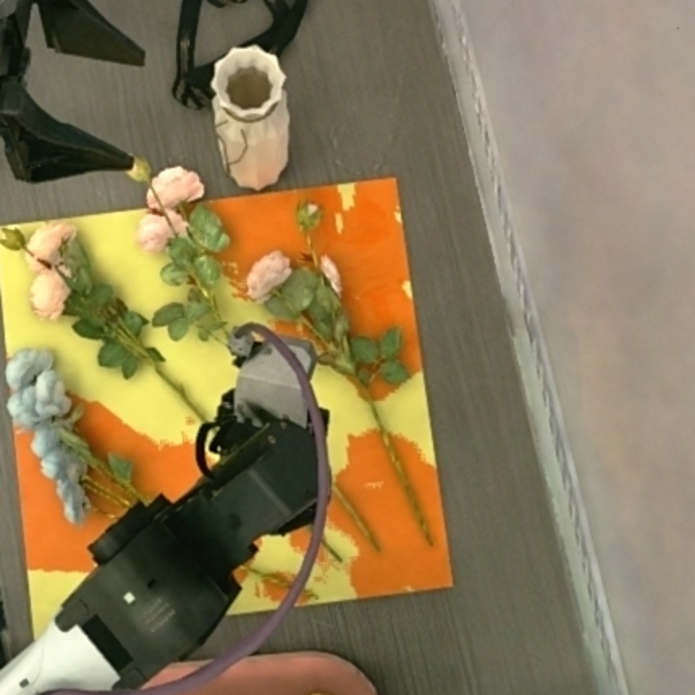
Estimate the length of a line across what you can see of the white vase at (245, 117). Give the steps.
Actual size ≈ 7.7 cm
Endpoints: (215, 117), (289, 117)
Size in the image = 289 - 215 = 74 px
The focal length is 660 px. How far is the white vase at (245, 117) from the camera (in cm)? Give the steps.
Depth = focal length × actual size / size in the image = 660 × 7.7 / 74 = 68.7 cm
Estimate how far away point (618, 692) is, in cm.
83.9
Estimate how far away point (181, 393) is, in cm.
84.0
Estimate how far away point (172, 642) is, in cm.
37.4
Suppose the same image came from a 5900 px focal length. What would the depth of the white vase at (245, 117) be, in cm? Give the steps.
Depth = focal length × actual size / size in the image = 5900 × 7.7 / 74 = 613.9 cm
